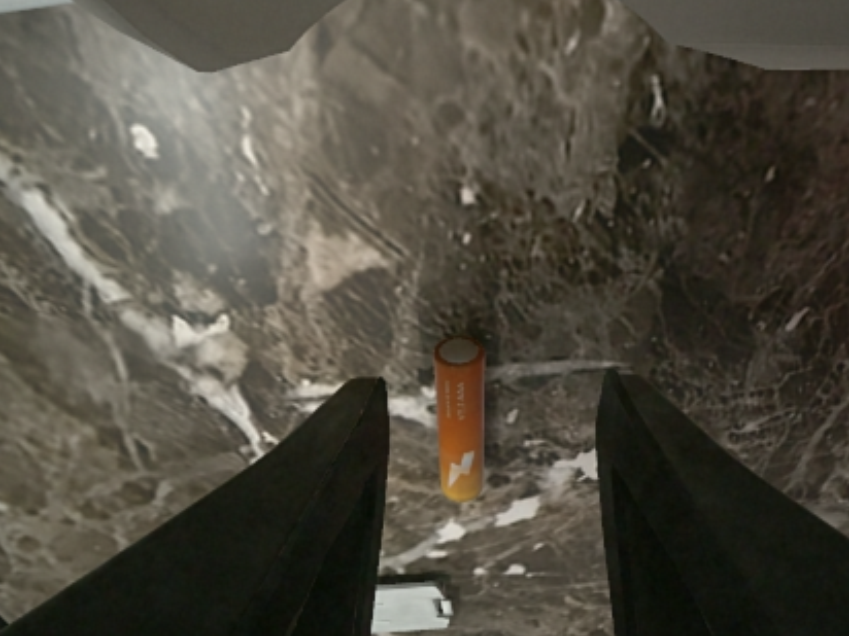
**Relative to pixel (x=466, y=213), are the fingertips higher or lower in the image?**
The fingertips are lower in the image.

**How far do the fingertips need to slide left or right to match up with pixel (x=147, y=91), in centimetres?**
Just about 5 cm to the left.

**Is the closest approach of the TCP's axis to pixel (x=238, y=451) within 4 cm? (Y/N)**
N.

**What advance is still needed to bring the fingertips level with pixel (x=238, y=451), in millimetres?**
About 24 mm along the axis.

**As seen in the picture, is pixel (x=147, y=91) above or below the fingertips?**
Pixel (x=147, y=91) appears above the fingertips in the picture.

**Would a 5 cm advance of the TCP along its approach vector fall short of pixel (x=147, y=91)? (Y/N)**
N.

